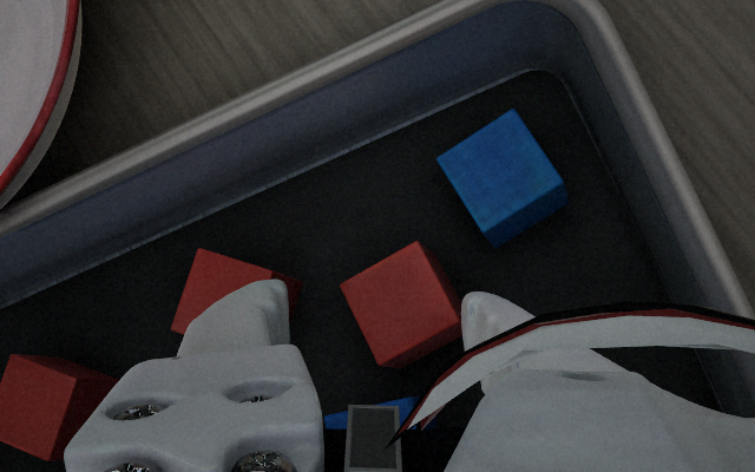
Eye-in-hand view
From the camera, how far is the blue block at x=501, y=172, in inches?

The camera is 6.9 in from the blue block at x=501, y=172.

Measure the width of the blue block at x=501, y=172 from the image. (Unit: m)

Just about 0.020 m.

